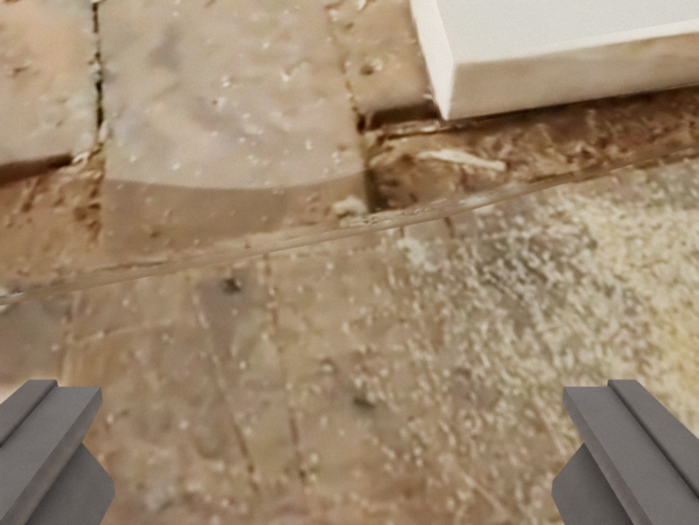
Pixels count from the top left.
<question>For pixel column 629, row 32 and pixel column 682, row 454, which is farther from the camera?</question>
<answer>Pixel column 629, row 32.</answer>
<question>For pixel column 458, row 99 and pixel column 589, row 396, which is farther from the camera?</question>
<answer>Pixel column 458, row 99.</answer>
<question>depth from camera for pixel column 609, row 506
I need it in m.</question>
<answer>0.094 m.</answer>
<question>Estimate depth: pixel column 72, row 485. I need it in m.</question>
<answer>0.100 m.</answer>
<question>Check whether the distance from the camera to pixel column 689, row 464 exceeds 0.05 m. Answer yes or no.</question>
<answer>Yes.</answer>
